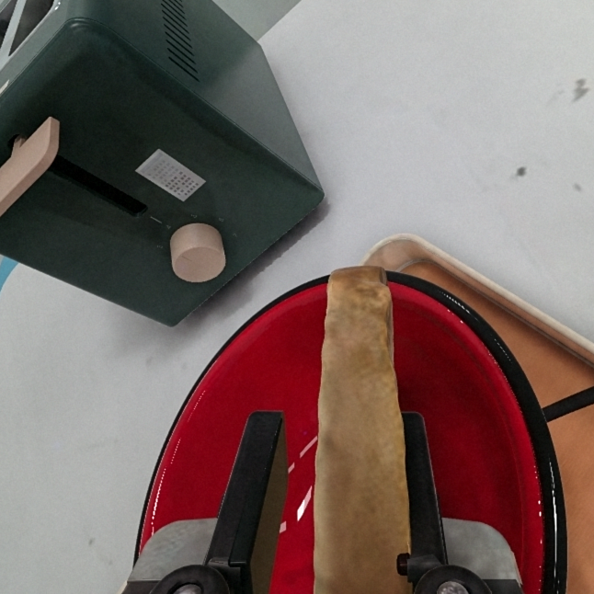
[request] Robot: what's my move to the green toaster seen at (117, 130) in my own frame, on all axes (cm)? Just the number. Use signs: + is right and down and forward.
[reply] (-10.8, -4.2, +15.3)
